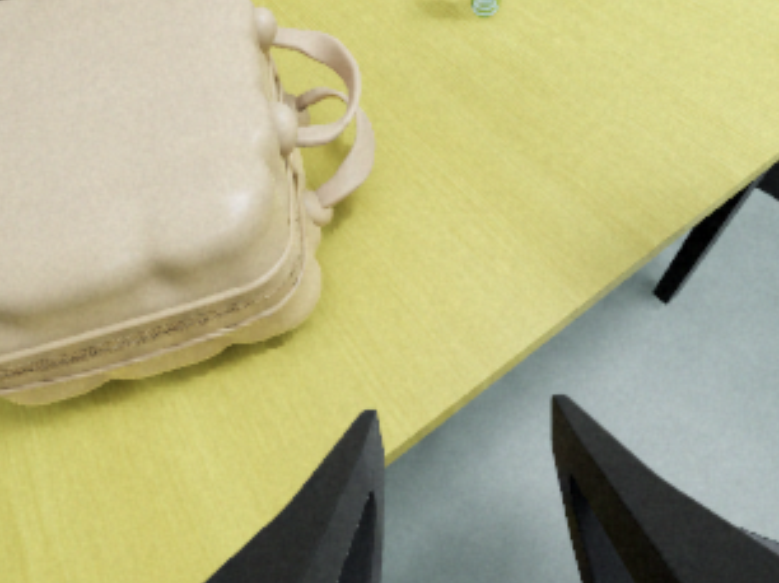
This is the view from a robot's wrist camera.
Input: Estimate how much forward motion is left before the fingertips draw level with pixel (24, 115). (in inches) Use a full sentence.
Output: The fingertips would draw even with pixel (24, 115) after a forward move of 9.4 inches.
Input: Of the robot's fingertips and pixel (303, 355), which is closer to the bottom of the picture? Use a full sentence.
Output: The robot's fingertips are nearer the bottom of the picture than pixel (303, 355).
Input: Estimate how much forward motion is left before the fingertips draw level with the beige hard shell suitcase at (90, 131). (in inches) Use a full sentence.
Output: The fingertips would draw even with the beige hard shell suitcase at (90, 131) after a forward move of 8.7 inches.
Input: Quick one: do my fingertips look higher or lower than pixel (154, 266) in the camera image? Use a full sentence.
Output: The fingertips are lower in the camera image.
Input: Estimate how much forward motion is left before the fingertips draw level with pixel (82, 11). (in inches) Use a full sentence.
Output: The fingertips would draw even with pixel (82, 11) after a forward move of 13.2 inches.
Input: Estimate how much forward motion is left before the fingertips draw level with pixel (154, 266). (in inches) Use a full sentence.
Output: The fingertips would draw even with pixel (154, 266) after a forward move of 6.2 inches.
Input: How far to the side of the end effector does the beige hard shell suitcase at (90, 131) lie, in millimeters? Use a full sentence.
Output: The off-center distance of the beige hard shell suitcase at (90, 131) from the gripper centerline is 208 millimeters left.
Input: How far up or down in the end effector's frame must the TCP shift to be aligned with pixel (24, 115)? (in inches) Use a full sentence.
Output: The gripper's vertical error to pixel (24, 115), expressed in its own frame, is 0.7 inches up.
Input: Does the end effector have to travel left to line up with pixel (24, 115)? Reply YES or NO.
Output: YES.
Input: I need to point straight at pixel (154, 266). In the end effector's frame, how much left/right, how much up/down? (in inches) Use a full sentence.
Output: To center pixel (154, 266) on the tool axis, the gripper moves 6.0 inches left and 1.8 inches down.
